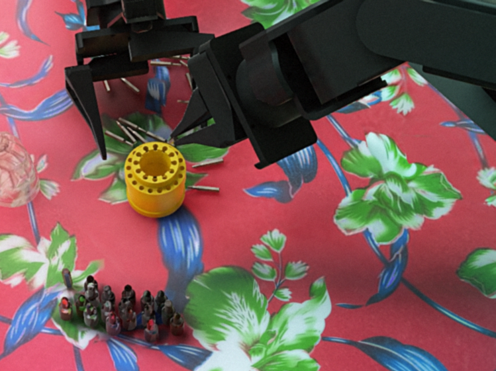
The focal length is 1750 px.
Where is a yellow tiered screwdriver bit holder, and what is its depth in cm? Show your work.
Position in the image: (161, 197)
Edge pixels: (155, 141), (155, 217)
Size in the image = 217 − 141 = 76 px
Physical size ≈ 6.5 cm
Distance = focal length × physical size ÷ size in the image = 1750 × 6.5 ÷ 76 = 149.7 cm
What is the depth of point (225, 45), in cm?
129.0
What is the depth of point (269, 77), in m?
1.25
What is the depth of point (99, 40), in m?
1.45
